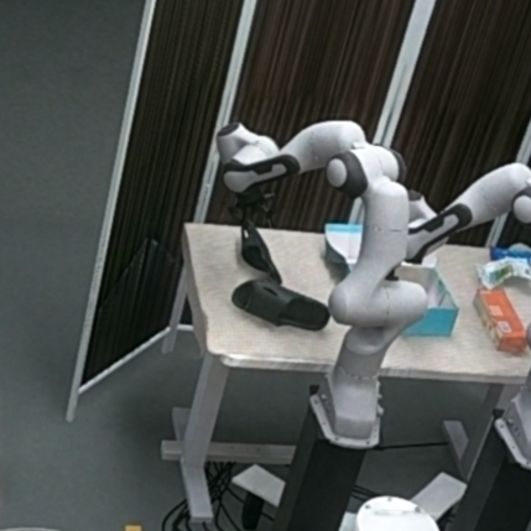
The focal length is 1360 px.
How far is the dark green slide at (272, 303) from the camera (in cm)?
374.7
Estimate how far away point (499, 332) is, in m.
3.851
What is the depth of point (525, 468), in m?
3.453
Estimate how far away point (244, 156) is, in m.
3.587
